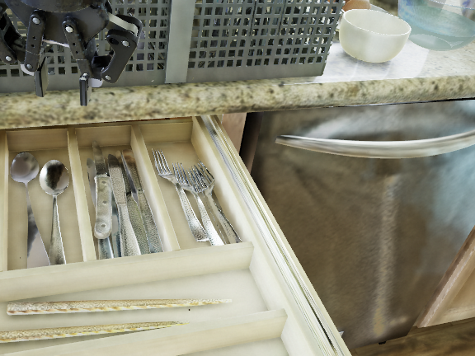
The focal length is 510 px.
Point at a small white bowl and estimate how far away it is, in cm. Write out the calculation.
Pixel: (387, 39)
Endpoints: (339, 28), (404, 44)
Size in pixels = √((404 − 339)² + (44 − 28)²) = 67 px
Actual size ≈ 10.2 cm
Distance = focal length × actual size / size in pixels = 510 × 10.2 / 67 = 77.6 cm
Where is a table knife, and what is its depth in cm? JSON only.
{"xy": [156, 241], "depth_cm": 61.0}
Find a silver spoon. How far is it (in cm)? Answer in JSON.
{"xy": [30, 167], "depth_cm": 69.9}
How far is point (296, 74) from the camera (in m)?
0.747
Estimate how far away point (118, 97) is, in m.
0.658
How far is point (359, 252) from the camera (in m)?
1.065
